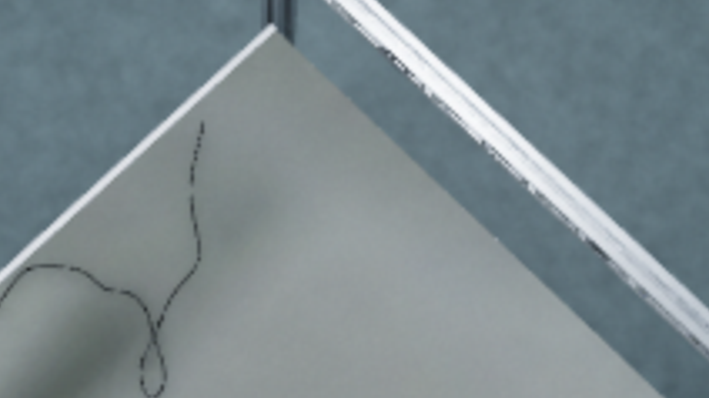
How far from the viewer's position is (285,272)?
2.893 meters

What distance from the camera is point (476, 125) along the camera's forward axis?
2.738 m

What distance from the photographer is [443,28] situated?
3808 millimetres

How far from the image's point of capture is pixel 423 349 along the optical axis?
286.9 cm

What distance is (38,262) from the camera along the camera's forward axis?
2.881 meters

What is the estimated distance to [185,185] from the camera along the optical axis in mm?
2925

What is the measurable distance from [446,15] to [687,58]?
0.457 m

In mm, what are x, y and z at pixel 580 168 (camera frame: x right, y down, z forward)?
(415, -55, 3738)

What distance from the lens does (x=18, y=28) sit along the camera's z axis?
377.1 centimetres

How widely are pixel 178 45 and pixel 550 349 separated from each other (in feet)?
3.921

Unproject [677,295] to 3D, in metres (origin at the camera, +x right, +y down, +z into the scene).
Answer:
(0.427, 0.129, 2.690)

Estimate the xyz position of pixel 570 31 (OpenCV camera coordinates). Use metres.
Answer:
(0.404, -0.313, 3.817)

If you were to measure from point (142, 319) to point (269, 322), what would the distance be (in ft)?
0.596

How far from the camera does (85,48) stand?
3.765m

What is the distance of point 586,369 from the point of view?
2.871 m
